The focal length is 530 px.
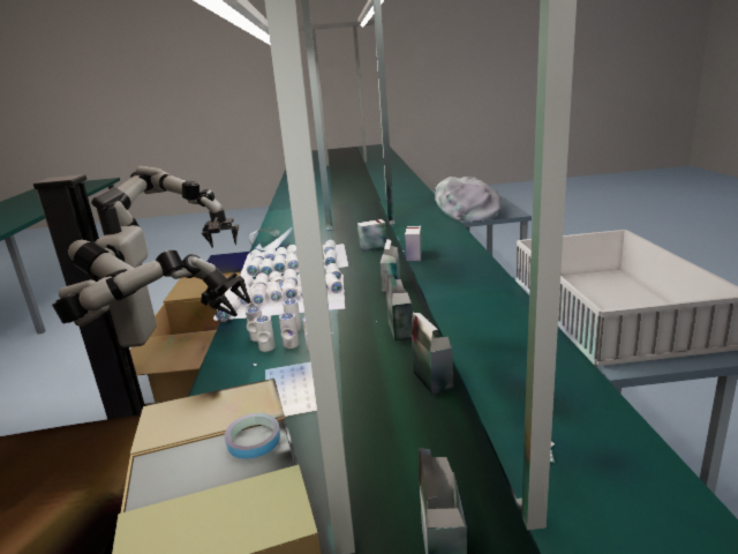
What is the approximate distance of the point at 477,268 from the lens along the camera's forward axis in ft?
6.676

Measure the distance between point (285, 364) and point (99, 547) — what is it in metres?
0.661

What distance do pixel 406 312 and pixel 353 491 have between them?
0.615 metres

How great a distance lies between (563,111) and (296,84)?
327 millimetres

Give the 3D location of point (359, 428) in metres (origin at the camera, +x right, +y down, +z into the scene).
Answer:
(-0.022, 0.338, 1.175)

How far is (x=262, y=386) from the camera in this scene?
1.094 m

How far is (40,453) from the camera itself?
113.3 cm

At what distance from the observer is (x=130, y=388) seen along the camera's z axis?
6.637 feet

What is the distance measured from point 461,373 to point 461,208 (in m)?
1.435

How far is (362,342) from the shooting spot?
1.553 m

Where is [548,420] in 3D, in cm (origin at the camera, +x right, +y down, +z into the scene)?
(27.6, 22.1, 81.1)

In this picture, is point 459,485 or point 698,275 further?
point 698,275

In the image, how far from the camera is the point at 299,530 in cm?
73.3

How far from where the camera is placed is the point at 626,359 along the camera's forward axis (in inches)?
52.39

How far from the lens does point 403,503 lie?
37.87 inches

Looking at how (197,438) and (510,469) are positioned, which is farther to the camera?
(510,469)

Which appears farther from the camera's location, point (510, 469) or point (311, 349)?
point (510, 469)
